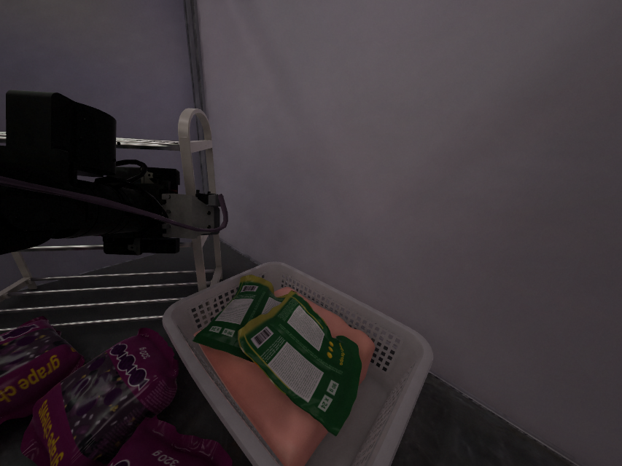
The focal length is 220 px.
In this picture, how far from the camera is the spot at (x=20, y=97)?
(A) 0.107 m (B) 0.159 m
(B) 0.159 m
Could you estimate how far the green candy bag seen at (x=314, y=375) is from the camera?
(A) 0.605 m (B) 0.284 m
(B) 0.284 m
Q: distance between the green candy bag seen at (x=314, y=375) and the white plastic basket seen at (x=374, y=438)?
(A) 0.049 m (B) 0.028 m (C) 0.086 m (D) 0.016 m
(C) 0.086 m
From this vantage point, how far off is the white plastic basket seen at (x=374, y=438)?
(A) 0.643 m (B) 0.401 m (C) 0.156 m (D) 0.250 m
(D) 0.250 m
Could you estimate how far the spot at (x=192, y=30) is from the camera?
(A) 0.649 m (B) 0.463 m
(A) 0.649 m
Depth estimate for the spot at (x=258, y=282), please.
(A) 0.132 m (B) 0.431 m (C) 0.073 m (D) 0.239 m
(B) 0.431 m
